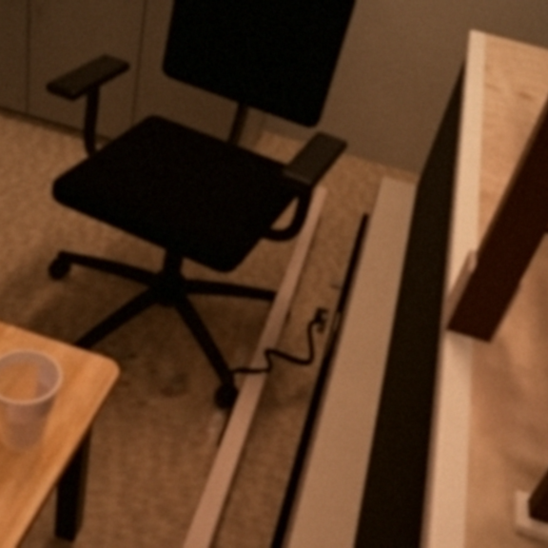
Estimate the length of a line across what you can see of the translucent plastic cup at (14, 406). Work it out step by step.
Physical size ~ 14.2 cm
Edge pixels: (3, 443), (32, 350)
Size in the image = sqrt((32 - 3)**2 + (443 - 350)**2) = 97 px
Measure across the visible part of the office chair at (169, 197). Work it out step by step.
Physical size ~ 57.6 cm
Edge pixels: (51, 191), (310, 206)
Size in the image = sqrt((310 - 51)**2 + (206 - 191)**2) = 259 px
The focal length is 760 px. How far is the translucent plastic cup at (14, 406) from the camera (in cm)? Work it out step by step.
Distance = focal length * physical size / size in the image = 760 * 14.2 / 97 = 111.3 cm
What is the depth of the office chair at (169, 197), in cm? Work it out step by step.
Distance = focal length * physical size / size in the image = 760 * 57.6 / 259 = 169.0 cm
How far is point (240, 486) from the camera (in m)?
1.68
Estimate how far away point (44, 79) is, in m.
2.66
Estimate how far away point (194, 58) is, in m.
1.89
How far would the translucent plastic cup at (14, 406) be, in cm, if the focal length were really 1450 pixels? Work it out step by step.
Distance = focal length * physical size / size in the image = 1450 * 14.2 / 97 = 212.3 cm
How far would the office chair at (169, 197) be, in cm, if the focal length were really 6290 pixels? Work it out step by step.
Distance = focal length * physical size / size in the image = 6290 * 57.6 / 259 = 1398.9 cm
